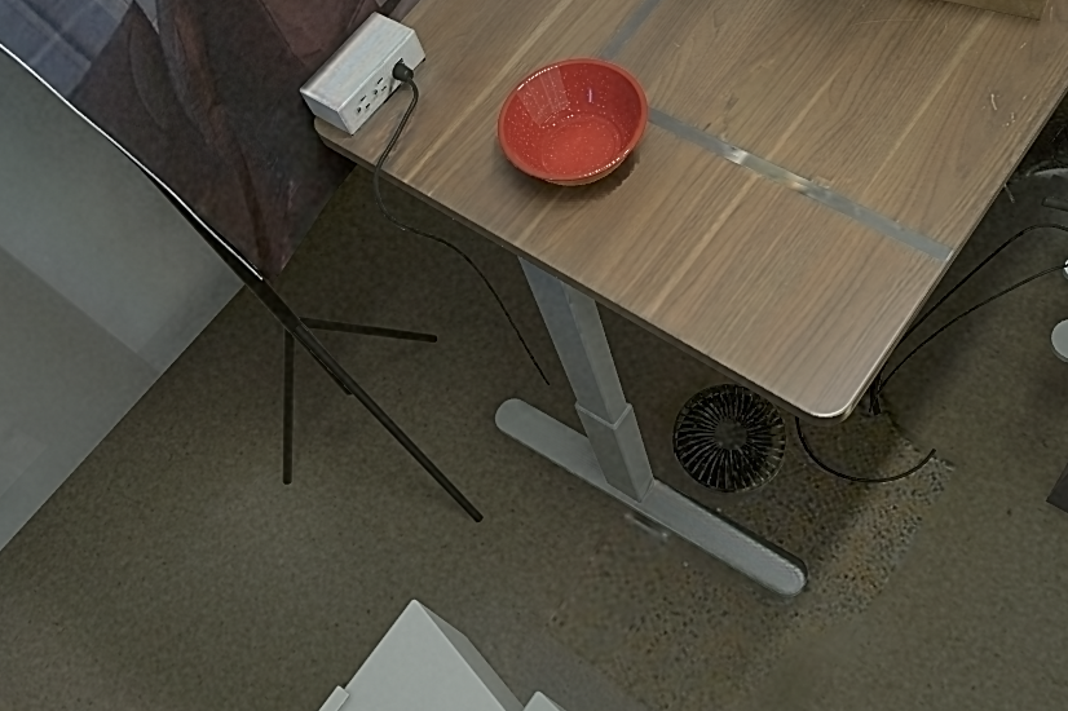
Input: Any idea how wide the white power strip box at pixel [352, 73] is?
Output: Approximately 82 mm.
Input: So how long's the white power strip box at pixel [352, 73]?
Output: Approximately 149 mm.
